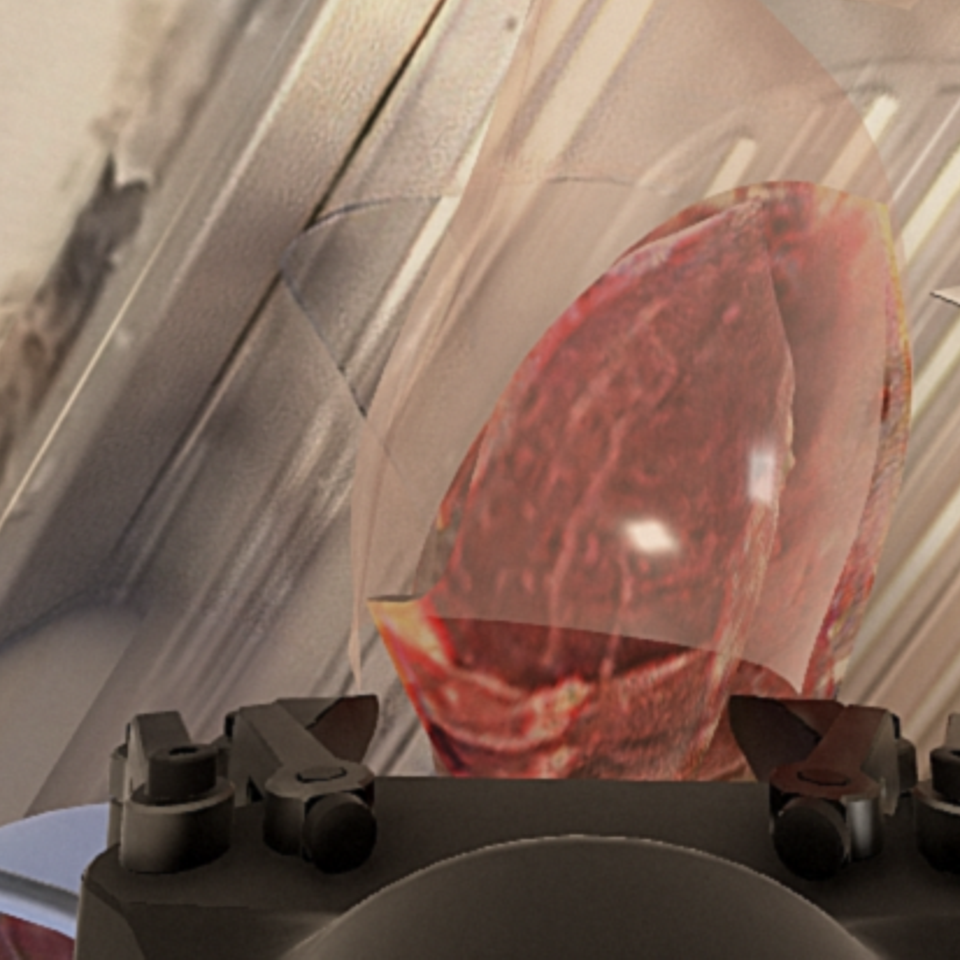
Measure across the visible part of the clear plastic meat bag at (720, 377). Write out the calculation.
Physical size ≈ 12.1 cm
Endpoints: (430, 267), (878, 438)
Apparent size = √((878 − 430)² + (438 − 267)²) = 480 px
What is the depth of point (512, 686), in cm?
18.1
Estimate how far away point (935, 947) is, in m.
0.062
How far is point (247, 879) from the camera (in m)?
0.070
